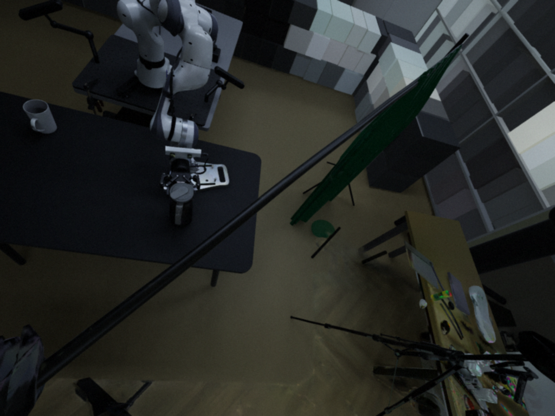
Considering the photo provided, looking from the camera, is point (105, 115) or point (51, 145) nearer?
point (51, 145)

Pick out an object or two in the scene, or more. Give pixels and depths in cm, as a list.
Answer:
- white mug (39, 110): 118.9 cm
- flask (178, 213): 103.6 cm

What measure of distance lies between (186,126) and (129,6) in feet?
1.70

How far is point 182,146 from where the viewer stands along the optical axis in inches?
44.35

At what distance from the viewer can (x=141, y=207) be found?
1.20 meters

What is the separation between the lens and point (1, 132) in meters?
1.16

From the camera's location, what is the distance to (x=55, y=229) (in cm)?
105.0

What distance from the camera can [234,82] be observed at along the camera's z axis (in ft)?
4.63

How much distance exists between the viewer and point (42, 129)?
3.906 feet

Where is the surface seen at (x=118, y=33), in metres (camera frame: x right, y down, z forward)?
(-0.946, -1.039, 1.611)

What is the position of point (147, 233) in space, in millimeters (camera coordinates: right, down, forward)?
(-555, 107, 1153)

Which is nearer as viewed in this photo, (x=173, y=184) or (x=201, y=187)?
(x=173, y=184)

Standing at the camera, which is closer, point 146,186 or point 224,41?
point 146,186

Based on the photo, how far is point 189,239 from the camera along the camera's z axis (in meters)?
1.20

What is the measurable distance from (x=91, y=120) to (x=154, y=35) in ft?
1.67

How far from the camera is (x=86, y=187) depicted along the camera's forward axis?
3.821ft

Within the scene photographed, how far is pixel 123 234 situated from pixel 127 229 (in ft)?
0.09

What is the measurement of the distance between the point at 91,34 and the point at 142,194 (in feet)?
2.83
